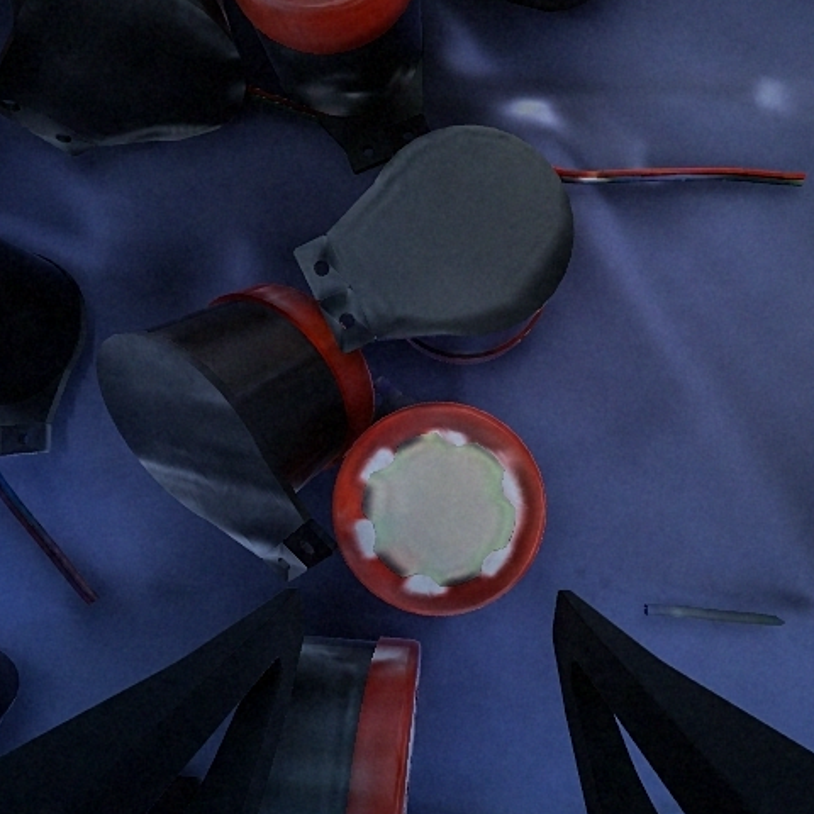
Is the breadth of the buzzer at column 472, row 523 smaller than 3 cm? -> no
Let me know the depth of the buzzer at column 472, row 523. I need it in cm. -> 10.6 cm
